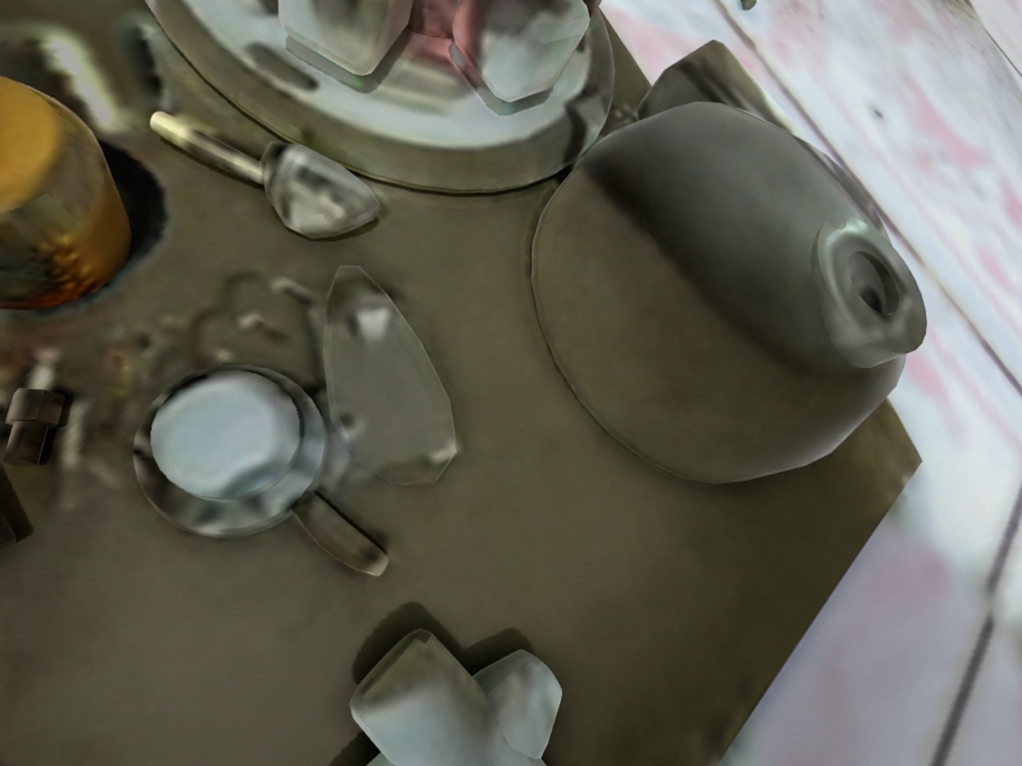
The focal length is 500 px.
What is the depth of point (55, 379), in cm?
8.2
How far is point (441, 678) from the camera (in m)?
0.07
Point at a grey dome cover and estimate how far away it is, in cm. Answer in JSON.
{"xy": [797, 302], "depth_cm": 9.3}
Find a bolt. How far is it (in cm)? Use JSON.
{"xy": [29, 422], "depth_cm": 7.5}
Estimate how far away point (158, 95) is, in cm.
10.4
